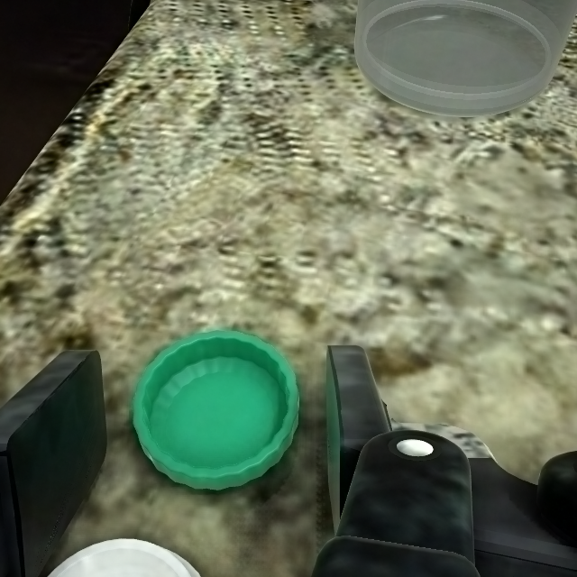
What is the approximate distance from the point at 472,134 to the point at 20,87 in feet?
6.24

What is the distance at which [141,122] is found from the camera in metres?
0.19

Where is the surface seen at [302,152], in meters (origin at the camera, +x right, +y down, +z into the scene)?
(0.004, -0.040, 0.179)

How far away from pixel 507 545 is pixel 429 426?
24 millimetres

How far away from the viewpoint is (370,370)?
3.87 inches

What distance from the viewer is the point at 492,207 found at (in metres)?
0.16

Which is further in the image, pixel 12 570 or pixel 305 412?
pixel 305 412

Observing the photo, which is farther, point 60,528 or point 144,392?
point 144,392

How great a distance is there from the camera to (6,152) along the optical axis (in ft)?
5.26

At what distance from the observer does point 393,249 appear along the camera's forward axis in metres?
0.15

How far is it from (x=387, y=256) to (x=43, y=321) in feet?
0.28

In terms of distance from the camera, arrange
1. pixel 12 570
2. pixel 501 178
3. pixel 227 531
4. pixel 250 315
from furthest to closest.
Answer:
pixel 501 178
pixel 250 315
pixel 227 531
pixel 12 570

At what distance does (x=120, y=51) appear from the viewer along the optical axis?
0.706 ft

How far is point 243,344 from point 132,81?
0.393 feet

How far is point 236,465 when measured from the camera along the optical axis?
0.354ft

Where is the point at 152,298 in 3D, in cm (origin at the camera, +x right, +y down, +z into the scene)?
(-3.2, 0.2, 14.5)

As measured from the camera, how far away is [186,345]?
0.12m
